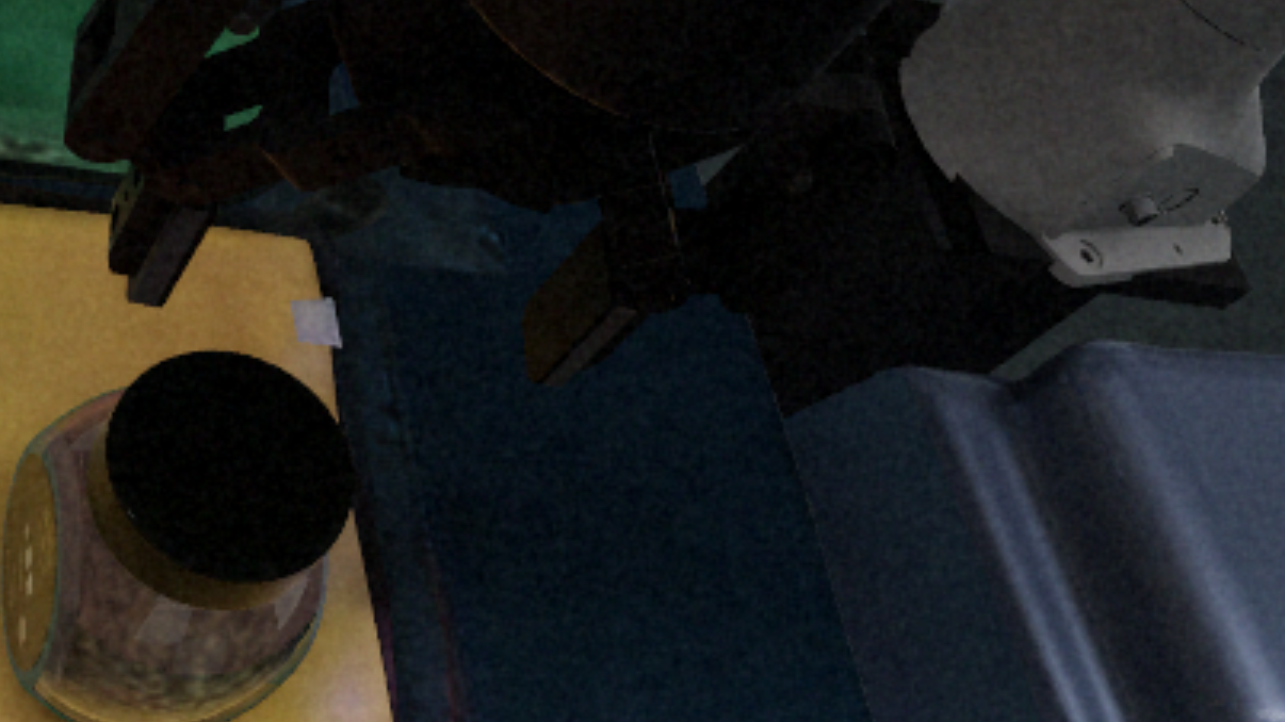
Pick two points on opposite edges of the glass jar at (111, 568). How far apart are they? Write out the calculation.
Real span: about 9.1 cm
Edge pixels: (11, 485), (266, 696)
Apparent span = sqrt((266 - 11)^2 + (696 - 485)^2) = 331 px
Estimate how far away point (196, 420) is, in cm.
38.8
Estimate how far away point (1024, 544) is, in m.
0.745
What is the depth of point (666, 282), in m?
0.319
